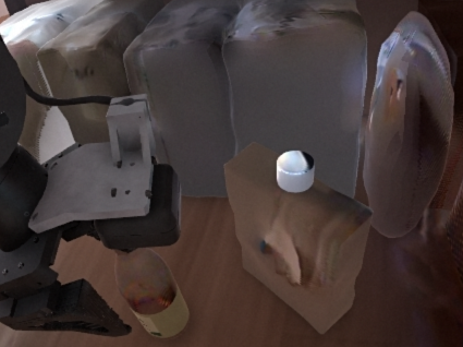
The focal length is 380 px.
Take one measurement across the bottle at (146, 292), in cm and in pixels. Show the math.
Real size ≈ 6.1 cm
Edges: (126, 302), (175, 279)
Size in pixels = sqrt((175 - 126)^2 + (302 - 279)^2) = 54 px
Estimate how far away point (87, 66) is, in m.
0.51
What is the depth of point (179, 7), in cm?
58.0
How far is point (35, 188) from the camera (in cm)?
19.4
